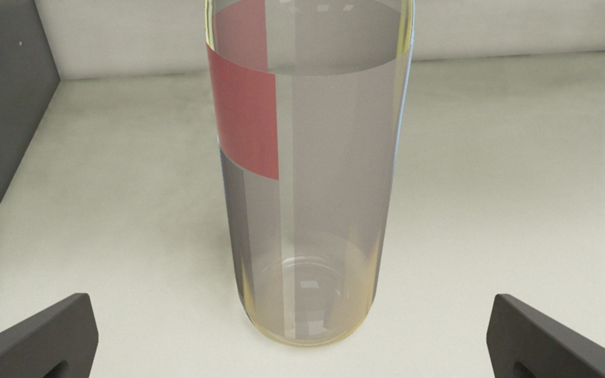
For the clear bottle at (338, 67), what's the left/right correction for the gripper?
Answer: right 1.1 centimeters
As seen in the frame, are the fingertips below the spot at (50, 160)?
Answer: yes
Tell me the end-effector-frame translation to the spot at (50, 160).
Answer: left 13.8 centimeters, down 4.1 centimeters and forward 17.1 centimeters
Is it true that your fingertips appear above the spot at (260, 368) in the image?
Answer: yes
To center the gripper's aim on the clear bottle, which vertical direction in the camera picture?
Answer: up
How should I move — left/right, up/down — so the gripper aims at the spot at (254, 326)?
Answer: left 1.7 centimeters and down 6.4 centimeters
